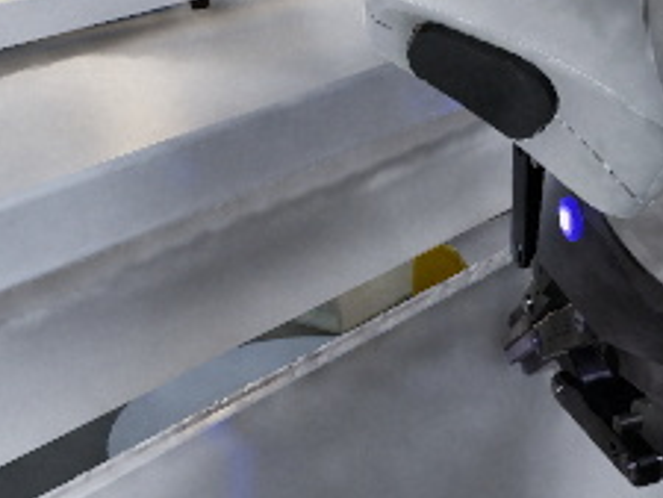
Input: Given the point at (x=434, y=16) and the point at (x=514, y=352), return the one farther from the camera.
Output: The point at (x=514, y=352)
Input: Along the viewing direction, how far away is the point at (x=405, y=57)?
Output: 0.204m
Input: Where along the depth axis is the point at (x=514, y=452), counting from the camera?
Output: 0.402m
